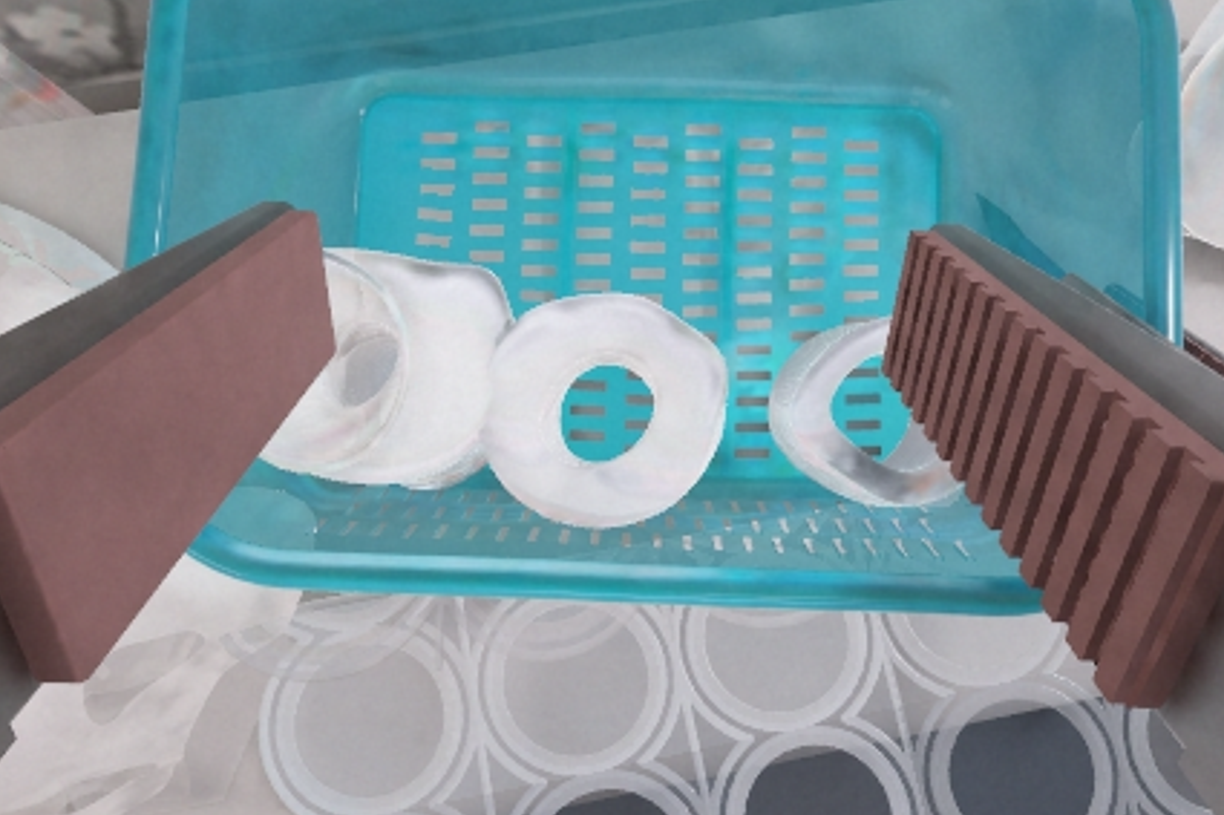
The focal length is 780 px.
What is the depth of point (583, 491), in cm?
23.8
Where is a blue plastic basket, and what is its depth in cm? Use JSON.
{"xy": [375, 27], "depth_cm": 27.5}
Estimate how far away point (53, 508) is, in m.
0.05
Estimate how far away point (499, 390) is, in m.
0.24
